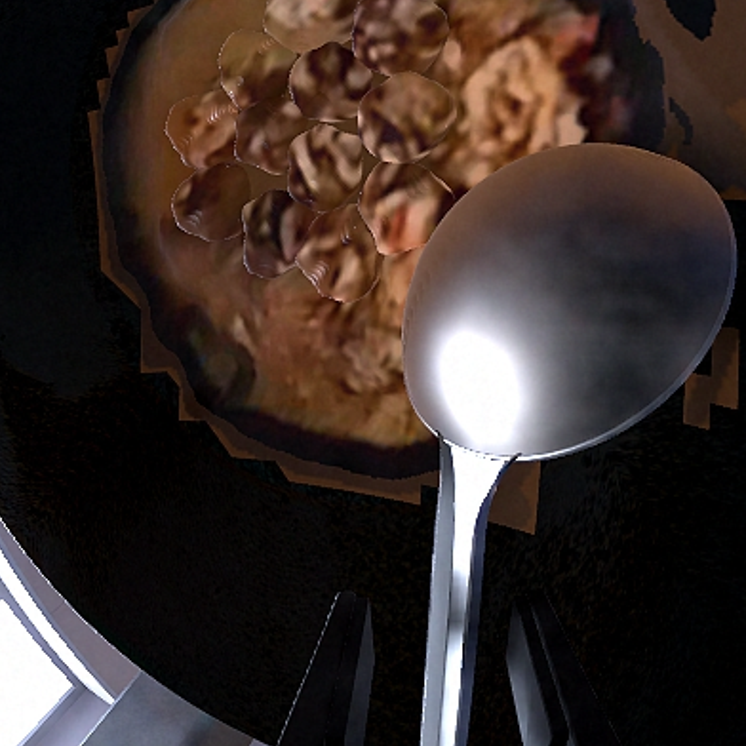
Input: Is the spot at pixel [267, 120] left or right of the gripper, and by how much?
Output: 5.9 cm to the left
Input: Give the straight-line distance between the spot at pixel [12, 282] and the tool tip.
Output: 22.6 cm
Input: Measure how far the spot at pixel [410, 501] sits above or below the gripper's centerline in the wrist view.
Output: 0.6 cm up
Input: Tell me the distance from the viewpoint to the spot at pixel [267, 120].
Output: 14.3 cm
Input: What is the lateral distance, with direction, from the gripper tips to the spot at pixel [410, 501]?
Output: 0.9 cm to the left
